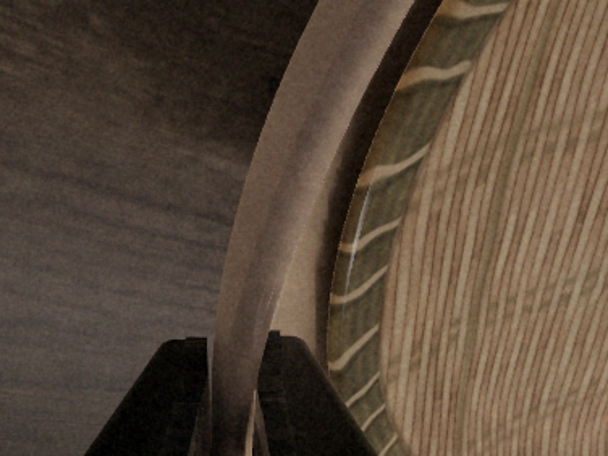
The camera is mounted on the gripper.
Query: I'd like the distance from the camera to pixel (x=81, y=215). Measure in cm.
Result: Maybe 18.8 centimeters.
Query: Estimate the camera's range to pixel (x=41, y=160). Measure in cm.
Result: It's 17.7 centimeters away.
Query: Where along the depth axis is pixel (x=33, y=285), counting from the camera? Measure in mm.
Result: Maybe 191 millimeters.
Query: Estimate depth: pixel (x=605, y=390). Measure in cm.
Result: I'd estimate 16.9 centimeters.
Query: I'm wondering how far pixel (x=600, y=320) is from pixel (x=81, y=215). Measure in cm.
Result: Approximately 12.1 centimeters.
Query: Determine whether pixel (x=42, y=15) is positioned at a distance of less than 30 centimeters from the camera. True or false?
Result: True
